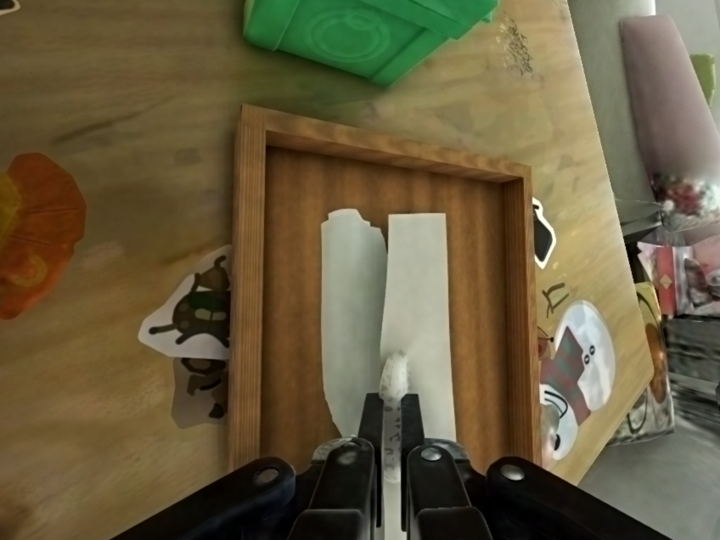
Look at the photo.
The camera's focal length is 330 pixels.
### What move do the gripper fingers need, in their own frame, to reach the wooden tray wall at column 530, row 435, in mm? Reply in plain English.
77 millimeters to the right, 40 millimeters down and 64 millimeters forward to reach the wooden tray wall at column 530, row 435.

